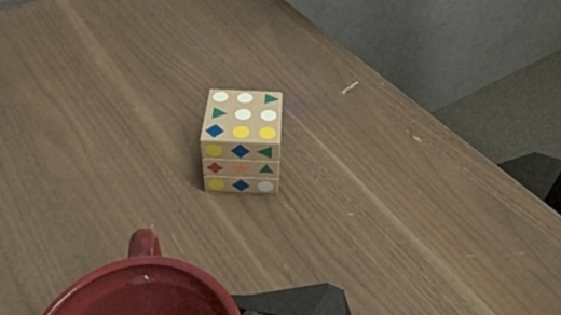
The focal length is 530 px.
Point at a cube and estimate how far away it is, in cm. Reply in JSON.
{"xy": [237, 168], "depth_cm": 38.8}
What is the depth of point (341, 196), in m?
0.41
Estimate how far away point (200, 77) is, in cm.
51.0
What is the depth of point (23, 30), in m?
0.55
